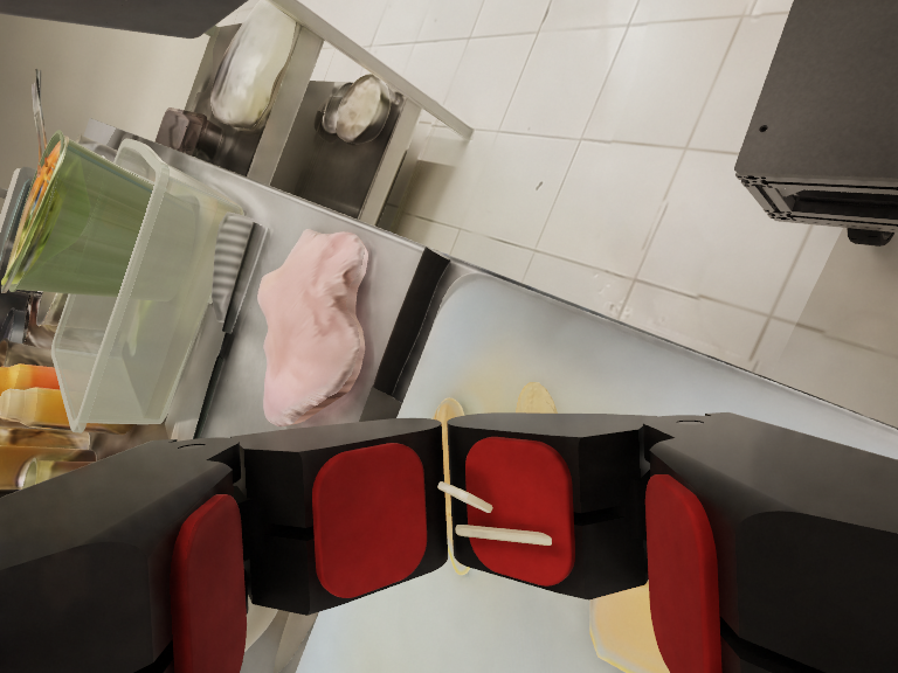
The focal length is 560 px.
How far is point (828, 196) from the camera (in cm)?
78.1
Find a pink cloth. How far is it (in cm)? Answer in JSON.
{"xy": [334, 265], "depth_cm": 48.3}
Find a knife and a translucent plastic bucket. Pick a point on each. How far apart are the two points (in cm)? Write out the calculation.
Knife: at (247, 262), depth ≈ 63.9 cm
Translucent plastic bucket: at (108, 223), depth ≈ 64.4 cm
Offset across the image ≈ 16.8 cm
Depth offset = 64.4 - 63.9 = 0.5 cm
Distance = sqrt(offset across the image^2 + depth offset^2) = sqrt(16.8^2 + 0.5^2) = 16.8 cm
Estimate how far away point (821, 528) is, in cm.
6.7
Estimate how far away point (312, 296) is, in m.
0.471
